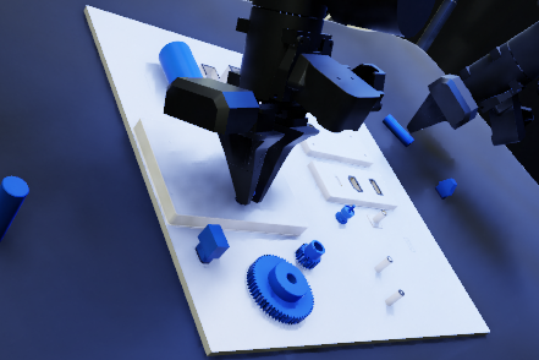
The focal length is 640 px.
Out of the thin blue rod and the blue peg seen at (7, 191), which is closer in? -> That's the blue peg.
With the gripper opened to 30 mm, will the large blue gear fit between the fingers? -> No
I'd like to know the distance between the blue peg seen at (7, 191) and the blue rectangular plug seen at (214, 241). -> Around 163 mm.
